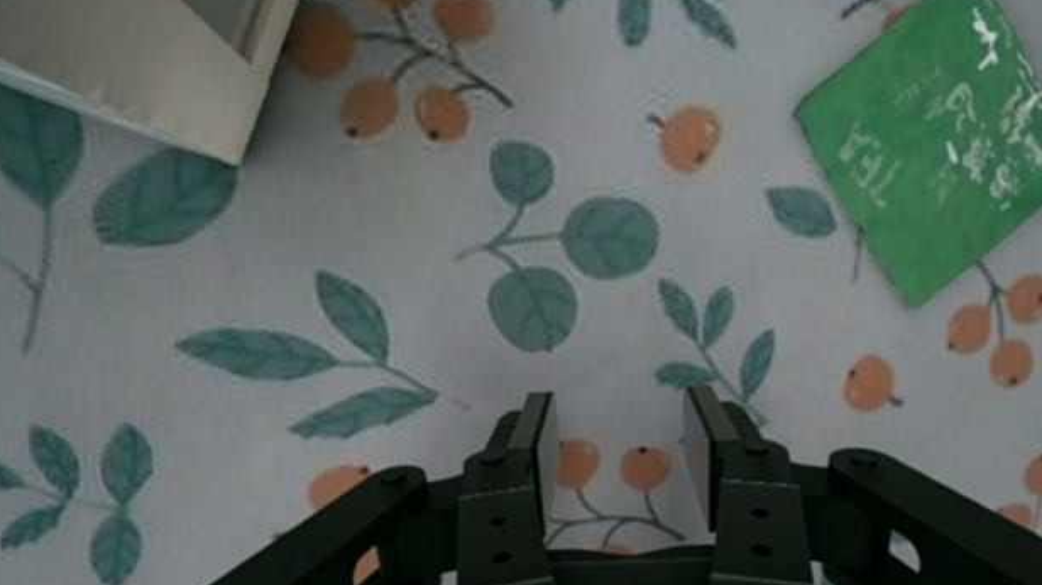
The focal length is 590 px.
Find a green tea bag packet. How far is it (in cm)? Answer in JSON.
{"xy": [931, 156], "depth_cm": 22.5}
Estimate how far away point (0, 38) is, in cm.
8.8
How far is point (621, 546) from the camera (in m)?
0.232
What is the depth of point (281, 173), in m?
0.188
